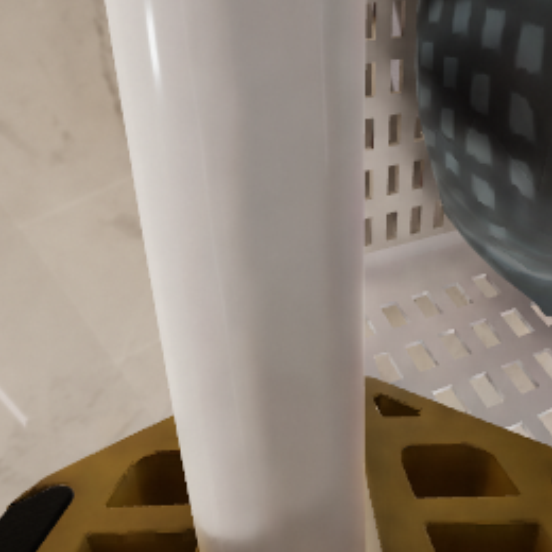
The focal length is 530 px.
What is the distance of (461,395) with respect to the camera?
0.148 metres

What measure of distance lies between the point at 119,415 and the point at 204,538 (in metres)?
0.161

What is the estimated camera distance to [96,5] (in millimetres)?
120

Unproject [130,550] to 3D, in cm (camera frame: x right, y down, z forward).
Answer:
(-1.4, 2.5, 6.2)

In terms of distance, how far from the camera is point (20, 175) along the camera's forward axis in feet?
0.461

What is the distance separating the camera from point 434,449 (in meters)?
0.071

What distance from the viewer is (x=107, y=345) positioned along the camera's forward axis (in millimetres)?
181

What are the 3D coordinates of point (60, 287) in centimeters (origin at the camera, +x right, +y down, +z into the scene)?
(-6.2, 0.0, 16.4)

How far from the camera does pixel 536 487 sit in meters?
0.062

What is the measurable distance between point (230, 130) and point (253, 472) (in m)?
0.024

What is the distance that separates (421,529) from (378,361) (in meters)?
0.170

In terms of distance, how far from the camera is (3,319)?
6.48 inches

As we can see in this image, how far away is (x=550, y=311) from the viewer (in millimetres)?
143

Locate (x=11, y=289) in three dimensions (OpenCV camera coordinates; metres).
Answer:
(-0.074, 0.000, 0.160)

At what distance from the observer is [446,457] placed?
7.2 centimetres
